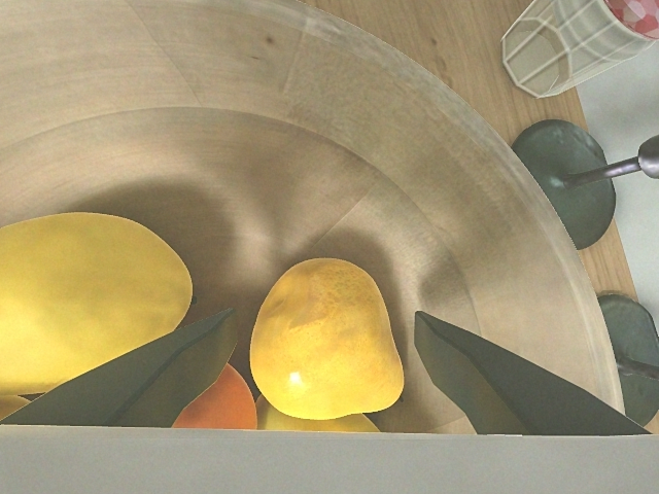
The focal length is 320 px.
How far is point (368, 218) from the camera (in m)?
0.169
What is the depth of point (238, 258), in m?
0.185
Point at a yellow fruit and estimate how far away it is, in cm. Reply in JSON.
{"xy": [333, 357], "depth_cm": 12.2}
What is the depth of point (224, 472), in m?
0.040
